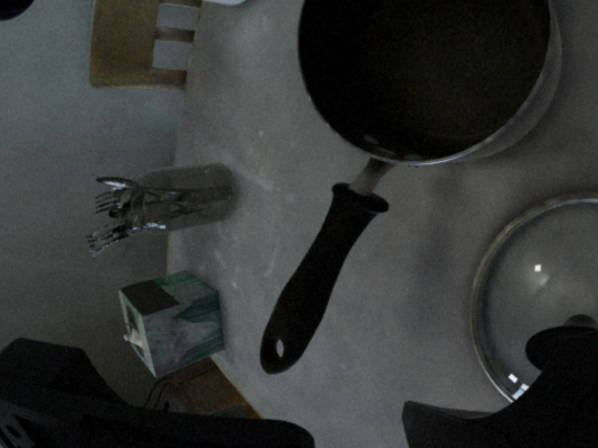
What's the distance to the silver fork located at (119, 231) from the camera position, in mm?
About 376 millimetres.

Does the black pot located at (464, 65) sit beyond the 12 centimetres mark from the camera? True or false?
True.

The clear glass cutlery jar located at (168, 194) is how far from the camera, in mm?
About 365 millimetres.

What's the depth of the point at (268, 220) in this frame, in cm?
About 40.0 centimetres.

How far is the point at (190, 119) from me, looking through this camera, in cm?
About 49.4 centimetres.

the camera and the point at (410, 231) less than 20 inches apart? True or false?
True.

